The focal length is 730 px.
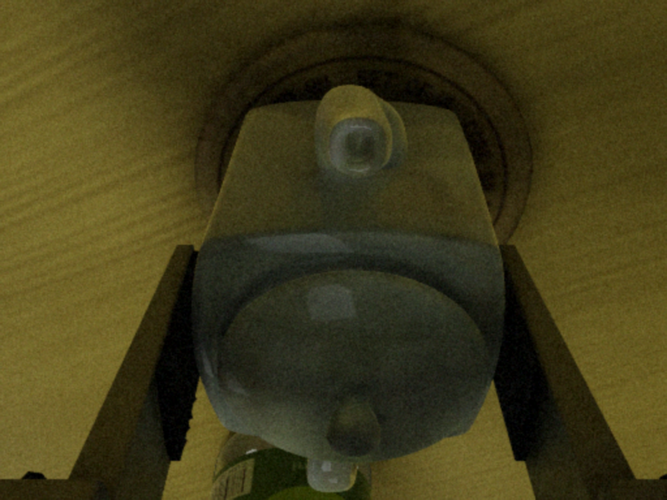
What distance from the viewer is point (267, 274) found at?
14.2 cm

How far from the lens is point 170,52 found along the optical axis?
0.641ft

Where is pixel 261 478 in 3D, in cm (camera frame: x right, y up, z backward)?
(-2.6, -8.1, -25.9)

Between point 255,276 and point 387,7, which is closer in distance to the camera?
point 255,276

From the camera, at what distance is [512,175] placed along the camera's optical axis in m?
0.211

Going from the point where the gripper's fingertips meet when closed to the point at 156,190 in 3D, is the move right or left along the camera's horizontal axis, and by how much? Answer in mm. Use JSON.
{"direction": "left", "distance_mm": 56}

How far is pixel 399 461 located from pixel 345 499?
48 mm

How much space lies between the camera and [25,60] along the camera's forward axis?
0.197 m

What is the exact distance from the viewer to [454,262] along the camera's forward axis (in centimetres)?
14.0

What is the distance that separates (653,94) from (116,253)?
16.8 cm

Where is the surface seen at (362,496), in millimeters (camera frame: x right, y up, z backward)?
(11, -91, -269)

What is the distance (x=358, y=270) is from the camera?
0.454 feet

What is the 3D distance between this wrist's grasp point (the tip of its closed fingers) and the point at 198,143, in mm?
64

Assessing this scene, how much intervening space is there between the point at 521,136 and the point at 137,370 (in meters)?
0.124

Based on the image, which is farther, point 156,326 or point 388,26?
point 388,26

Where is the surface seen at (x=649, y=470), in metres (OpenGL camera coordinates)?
(0.131, -0.091, -0.304)

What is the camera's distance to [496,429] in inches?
11.36

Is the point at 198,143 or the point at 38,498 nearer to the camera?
the point at 38,498

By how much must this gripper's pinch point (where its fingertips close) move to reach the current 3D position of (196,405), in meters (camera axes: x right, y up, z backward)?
(-0.056, -0.050, -0.104)

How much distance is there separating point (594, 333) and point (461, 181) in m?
0.127

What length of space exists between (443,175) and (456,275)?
0.085 ft

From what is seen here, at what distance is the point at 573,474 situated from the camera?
11.8 cm

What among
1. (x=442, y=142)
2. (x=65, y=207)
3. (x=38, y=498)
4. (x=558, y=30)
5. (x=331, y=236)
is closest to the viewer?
(x=38, y=498)

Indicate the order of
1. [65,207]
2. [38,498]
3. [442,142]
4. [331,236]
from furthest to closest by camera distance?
[65,207] > [442,142] > [331,236] > [38,498]

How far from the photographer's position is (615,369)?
26.7cm

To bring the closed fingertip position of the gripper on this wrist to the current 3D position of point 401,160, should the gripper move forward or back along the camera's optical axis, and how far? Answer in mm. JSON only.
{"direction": "back", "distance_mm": 21}

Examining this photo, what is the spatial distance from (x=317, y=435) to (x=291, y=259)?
0.136 ft
